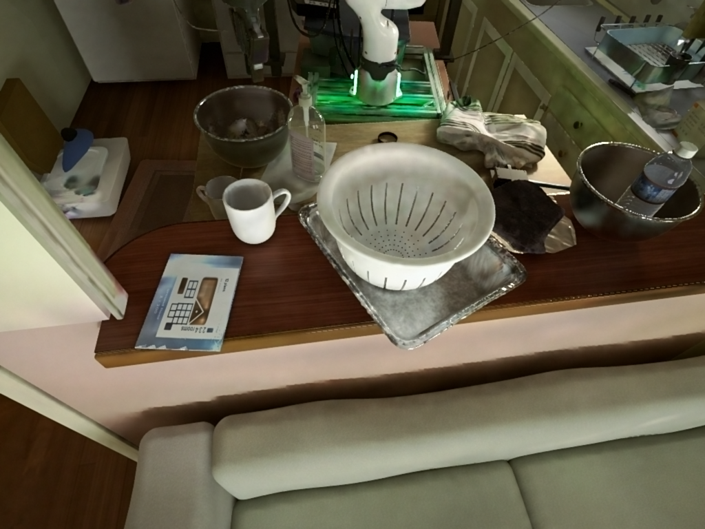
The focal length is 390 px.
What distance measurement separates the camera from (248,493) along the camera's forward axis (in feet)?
3.173

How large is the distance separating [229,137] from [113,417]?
31.67 inches

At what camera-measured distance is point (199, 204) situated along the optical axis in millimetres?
1005

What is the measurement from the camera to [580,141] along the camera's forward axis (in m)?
1.634

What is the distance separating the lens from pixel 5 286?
52.7 centimetres

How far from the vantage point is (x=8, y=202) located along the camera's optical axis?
0.431 meters

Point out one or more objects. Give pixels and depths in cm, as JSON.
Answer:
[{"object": "white striped towel", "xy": [509, 149], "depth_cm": 114.2}, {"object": "clear plastic water bottle", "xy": [646, 189], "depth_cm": 68.9}, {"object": "dark cloth", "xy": [527, 230], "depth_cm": 75.8}, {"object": "booklet", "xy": [195, 286], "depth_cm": 66.5}, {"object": "metal bowl", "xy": [225, 127], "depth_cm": 114.0}]

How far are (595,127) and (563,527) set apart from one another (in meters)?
1.395

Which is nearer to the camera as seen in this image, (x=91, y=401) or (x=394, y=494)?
(x=91, y=401)

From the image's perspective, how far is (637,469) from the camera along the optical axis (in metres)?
1.104

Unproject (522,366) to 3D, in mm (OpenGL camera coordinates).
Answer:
(497, -298, -1141)

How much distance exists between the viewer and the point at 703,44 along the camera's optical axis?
1.366 metres

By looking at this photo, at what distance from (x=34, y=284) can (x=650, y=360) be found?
1.639 m

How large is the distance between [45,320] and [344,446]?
620mm

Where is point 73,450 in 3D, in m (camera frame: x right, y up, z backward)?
(-1.053, -0.702, -1.477)

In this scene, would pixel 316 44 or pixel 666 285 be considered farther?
pixel 316 44

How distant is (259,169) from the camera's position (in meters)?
1.097

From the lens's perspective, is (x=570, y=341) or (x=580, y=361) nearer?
(x=570, y=341)
